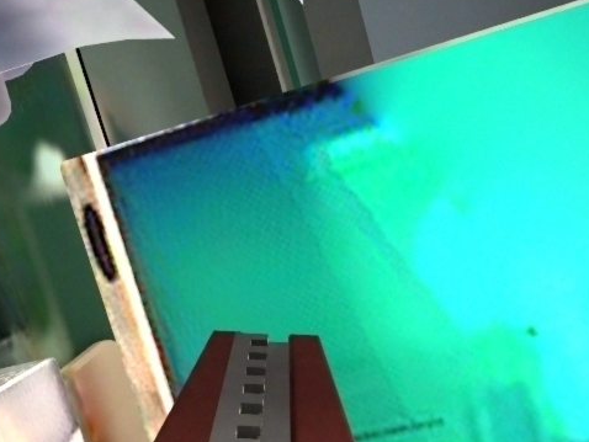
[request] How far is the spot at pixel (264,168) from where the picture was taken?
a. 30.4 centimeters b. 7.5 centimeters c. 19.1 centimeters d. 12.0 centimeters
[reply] a
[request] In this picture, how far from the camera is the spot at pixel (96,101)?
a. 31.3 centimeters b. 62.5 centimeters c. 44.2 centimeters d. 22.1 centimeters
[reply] b
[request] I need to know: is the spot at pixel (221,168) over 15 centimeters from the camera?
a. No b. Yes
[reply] b
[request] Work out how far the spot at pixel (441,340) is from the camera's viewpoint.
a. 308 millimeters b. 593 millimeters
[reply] a
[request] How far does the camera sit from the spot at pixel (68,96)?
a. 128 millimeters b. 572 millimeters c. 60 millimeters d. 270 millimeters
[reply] b
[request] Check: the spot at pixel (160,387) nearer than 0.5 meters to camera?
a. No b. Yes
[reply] b
